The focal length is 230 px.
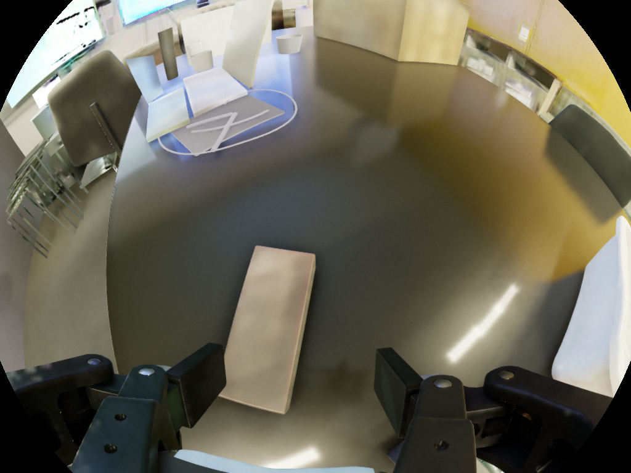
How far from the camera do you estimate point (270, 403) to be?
0.126m

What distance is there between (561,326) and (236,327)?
358mm

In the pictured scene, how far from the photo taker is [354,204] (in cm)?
24.6

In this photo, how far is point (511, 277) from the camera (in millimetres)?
194

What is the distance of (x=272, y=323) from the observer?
0.156 meters

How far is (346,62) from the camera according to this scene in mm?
533

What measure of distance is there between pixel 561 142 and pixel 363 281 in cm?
84.7

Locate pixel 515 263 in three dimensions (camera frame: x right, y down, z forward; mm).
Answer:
(234, 32, 202)

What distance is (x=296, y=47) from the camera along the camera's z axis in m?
0.587

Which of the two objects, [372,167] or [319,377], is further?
[372,167]

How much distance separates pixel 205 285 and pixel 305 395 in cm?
13.1

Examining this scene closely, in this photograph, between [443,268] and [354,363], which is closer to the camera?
[354,363]

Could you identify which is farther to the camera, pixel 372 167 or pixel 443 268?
pixel 372 167

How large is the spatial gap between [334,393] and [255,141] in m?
0.321

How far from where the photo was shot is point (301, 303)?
164 millimetres

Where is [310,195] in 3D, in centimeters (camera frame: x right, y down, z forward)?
(-0.5, -4.5, 25.3)

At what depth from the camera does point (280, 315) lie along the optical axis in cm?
15.9
